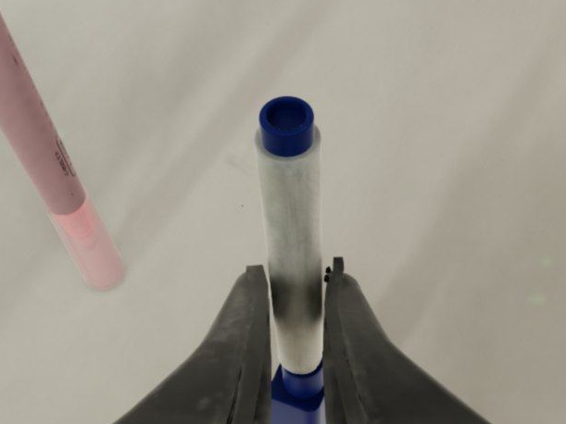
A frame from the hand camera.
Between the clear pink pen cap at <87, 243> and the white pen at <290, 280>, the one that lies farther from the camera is the clear pink pen cap.
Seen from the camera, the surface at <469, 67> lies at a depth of 29.3 centimeters.
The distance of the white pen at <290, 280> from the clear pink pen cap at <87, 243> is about 11.2 centimeters.
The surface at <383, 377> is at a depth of 9.2 centimeters.
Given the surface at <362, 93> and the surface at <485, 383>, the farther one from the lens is the surface at <362, 93>.
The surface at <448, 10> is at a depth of 31.1 centimeters.
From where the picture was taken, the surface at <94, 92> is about 29.9 centimeters away.
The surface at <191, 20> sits 31.8 centimeters from the camera.
